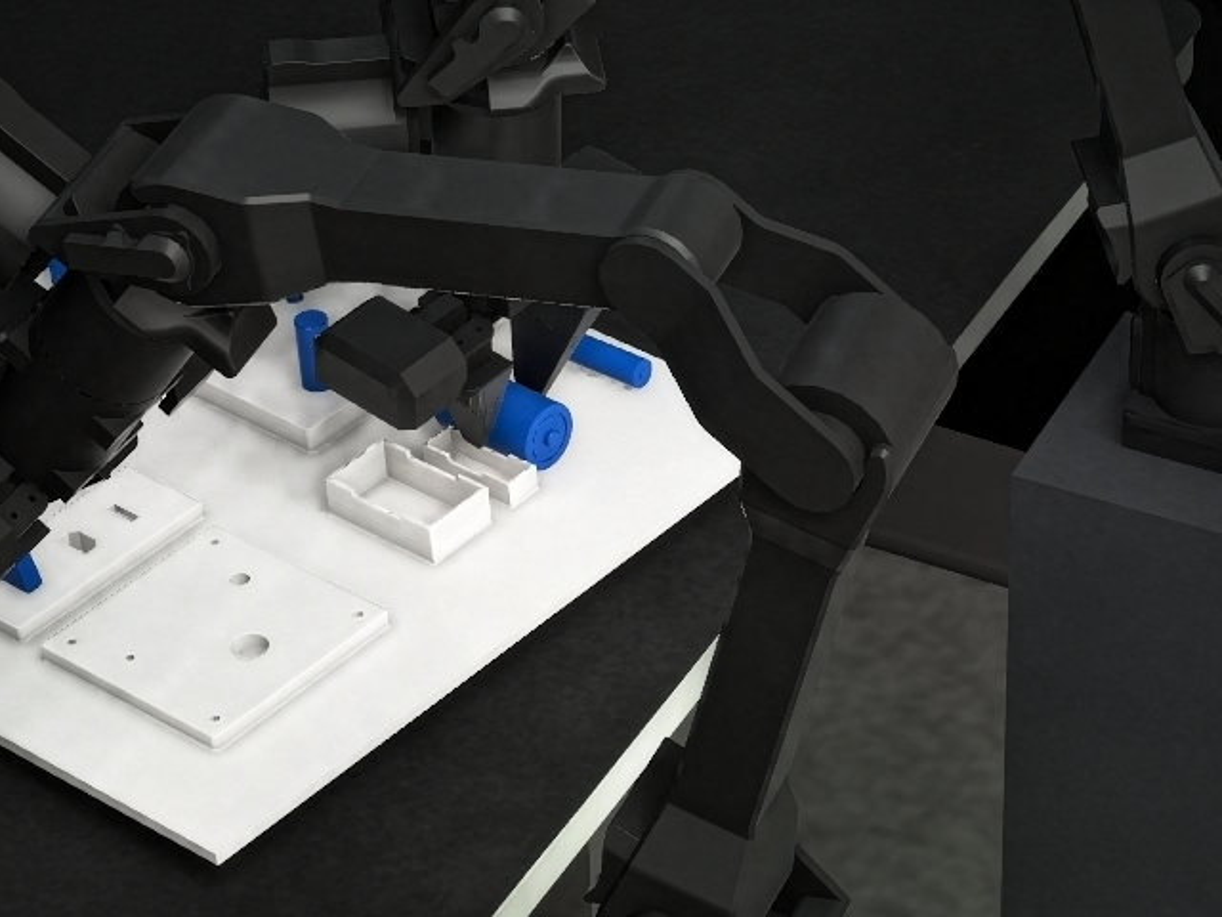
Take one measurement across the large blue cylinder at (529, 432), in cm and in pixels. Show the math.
Physical span ≈ 3.1 cm
Edges: (519, 458), (545, 395)
Apparent span = sqrt((545 - 519)^2 + (458 - 395)^2) = 68 px
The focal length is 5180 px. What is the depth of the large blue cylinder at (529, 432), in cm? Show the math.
Depth = focal length * physical span / apparent span = 5180 * 3.1 / 68 = 236.1 cm
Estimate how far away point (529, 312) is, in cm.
236.9
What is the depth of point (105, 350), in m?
1.938
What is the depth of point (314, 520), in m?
2.364
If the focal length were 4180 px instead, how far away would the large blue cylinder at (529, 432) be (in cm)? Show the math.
Depth = focal length * physical span / apparent span = 4180 * 3.1 / 68 = 190.6 cm
